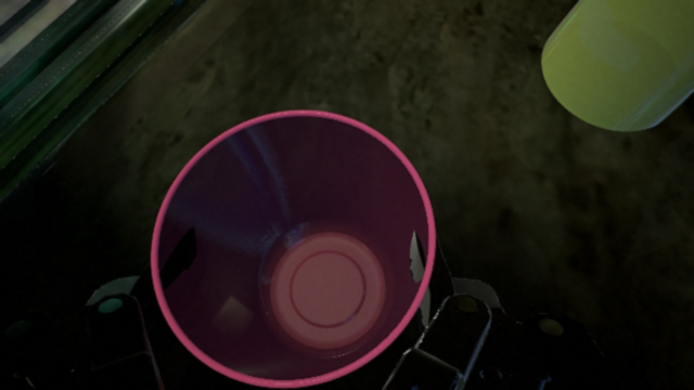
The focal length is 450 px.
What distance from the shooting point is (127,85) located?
24.0cm

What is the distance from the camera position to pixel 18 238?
20.9 centimetres

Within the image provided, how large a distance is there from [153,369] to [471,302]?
71mm

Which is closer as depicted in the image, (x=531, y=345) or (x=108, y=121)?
(x=531, y=345)

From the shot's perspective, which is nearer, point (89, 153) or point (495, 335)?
point (495, 335)

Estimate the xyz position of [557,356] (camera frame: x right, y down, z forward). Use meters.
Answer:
(0.045, 0.035, 0.095)

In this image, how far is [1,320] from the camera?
0.104 metres

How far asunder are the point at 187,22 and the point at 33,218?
133 millimetres

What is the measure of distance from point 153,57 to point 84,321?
0.179 m

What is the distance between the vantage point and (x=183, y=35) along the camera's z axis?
0.252 m

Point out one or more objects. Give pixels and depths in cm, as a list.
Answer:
- plastic cup (280, 208): 18.1 cm

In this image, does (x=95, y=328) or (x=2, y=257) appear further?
(x=2, y=257)

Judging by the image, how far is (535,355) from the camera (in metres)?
0.100

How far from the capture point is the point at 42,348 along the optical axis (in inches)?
4.01

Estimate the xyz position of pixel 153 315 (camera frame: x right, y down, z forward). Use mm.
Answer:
(-51, 32, 117)

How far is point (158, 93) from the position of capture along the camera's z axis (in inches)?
9.37

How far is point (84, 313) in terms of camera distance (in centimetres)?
11.3
